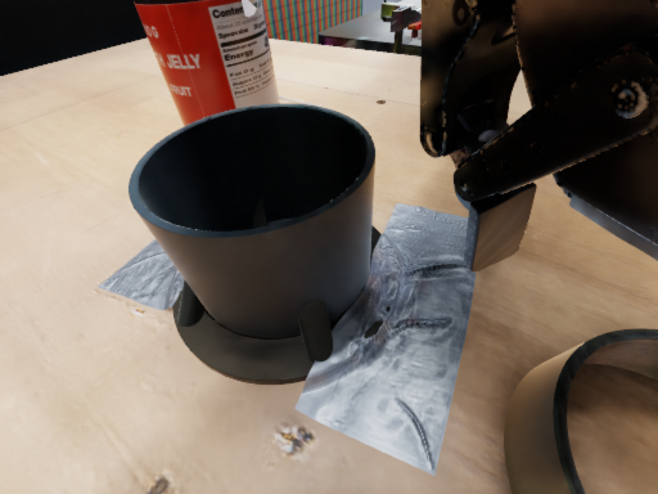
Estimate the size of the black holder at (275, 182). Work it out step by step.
Physical span ≈ 11.1 cm
Opposite edges: (247, 107), (267, 384)
Span in pixels = √((267 − 247)² + (384 − 107)²) = 278 px
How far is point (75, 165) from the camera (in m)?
0.24
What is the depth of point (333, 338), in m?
0.12
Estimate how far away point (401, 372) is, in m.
0.12
